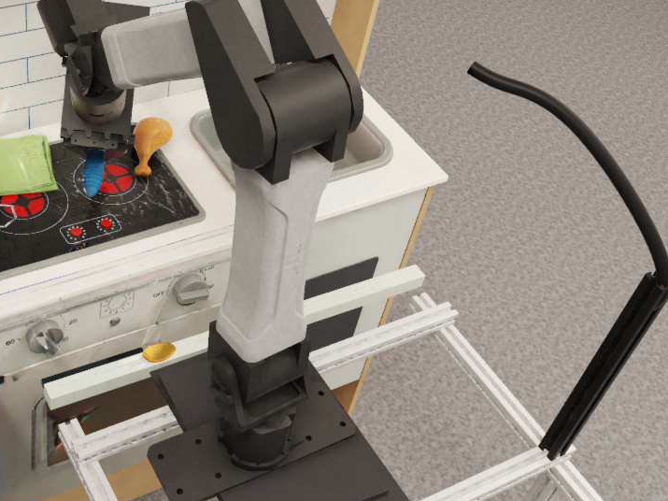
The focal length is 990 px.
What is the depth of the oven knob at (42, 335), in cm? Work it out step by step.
Physical size ≈ 4.2 cm
Edge pixels: (25, 334), (62, 338)
Size in pixels = √((62 - 25)² + (338 - 334)²) = 37 px
Distance = focal length · physical size / size in pixels = 990 · 4.2 / 37 = 112.4 cm
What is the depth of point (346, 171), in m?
1.26
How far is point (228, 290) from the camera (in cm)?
83.0
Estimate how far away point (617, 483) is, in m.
1.74
